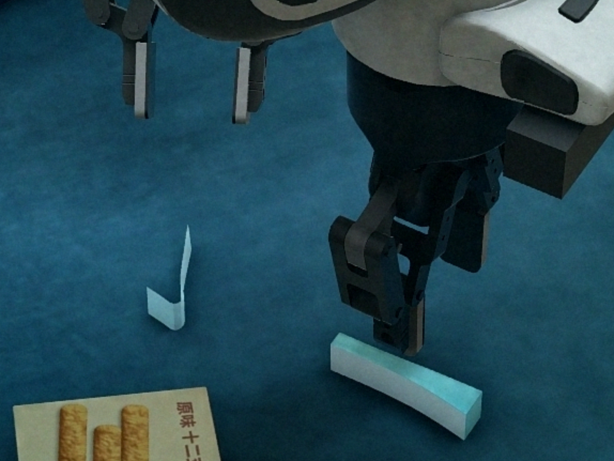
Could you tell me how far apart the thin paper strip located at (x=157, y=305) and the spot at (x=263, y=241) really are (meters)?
0.07 metres.
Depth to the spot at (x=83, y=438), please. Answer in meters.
0.94 metres.
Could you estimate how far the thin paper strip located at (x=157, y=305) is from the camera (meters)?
1.05 metres.
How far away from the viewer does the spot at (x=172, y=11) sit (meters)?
0.72 metres.
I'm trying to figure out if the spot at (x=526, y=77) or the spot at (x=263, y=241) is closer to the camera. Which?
The spot at (x=526, y=77).
